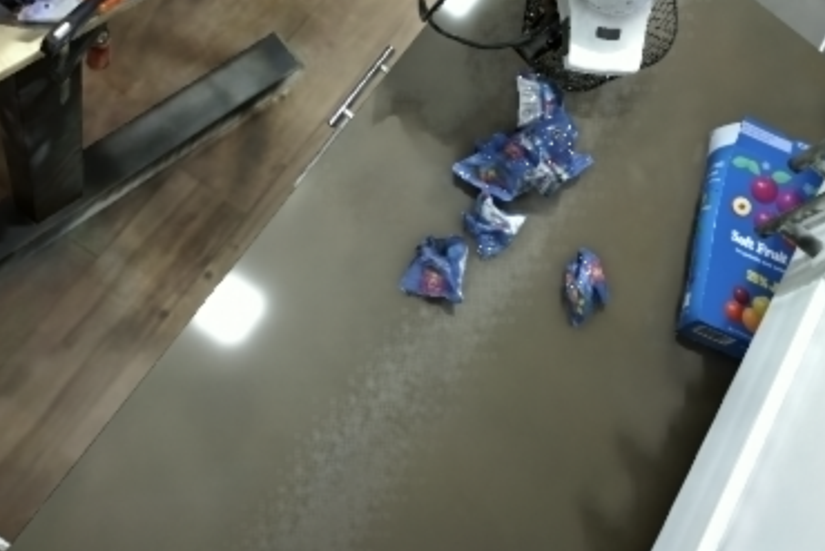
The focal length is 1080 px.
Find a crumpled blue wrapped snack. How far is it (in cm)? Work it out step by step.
Pixel: (500, 235)
Edges: (475, 205), (512, 242)
Size in the image = sqrt((512 - 475)^2 + (242 - 205)^2) = 52 px
True size: about 5.4 cm
Depth = focal length * true size / size in the image = 1080 * 5.4 / 52 = 112.2 cm
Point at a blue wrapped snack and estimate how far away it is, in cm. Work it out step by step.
Pixel: (545, 143)
Edges: (533, 125), (567, 178)
Size in the image = sqrt((567 - 533)^2 + (178 - 125)^2) = 63 px
True size: about 6.8 cm
Depth = focal length * true size / size in the image = 1080 * 6.8 / 63 = 116.6 cm
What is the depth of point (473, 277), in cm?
109.9
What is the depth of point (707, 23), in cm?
132.8
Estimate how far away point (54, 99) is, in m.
1.356
